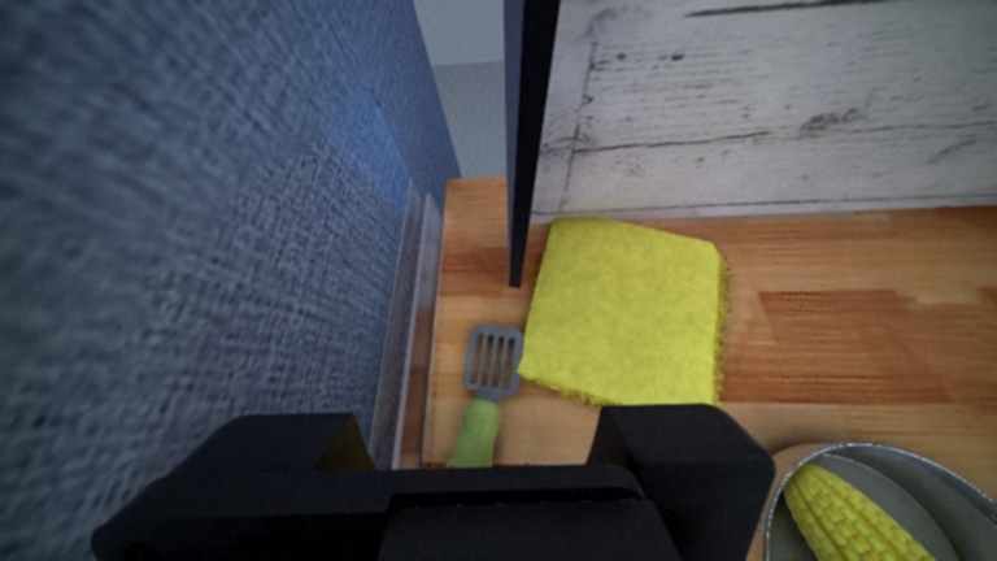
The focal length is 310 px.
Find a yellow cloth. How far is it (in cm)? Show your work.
Pixel: (604, 303)
Opposite edges: (530, 300), (726, 340)
Apparent size = √((726 − 530)² + (340 − 300)²) = 200 px
Physical size ≈ 10.9 cm
Distance from the camera = focal length × physical size ÷ apparent size = 310 × 10.9 ÷ 200 = 16.9 cm
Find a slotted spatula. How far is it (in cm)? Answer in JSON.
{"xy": [483, 413], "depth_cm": 15.4}
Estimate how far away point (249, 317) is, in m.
0.095
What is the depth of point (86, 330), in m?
0.059
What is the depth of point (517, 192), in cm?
10.7
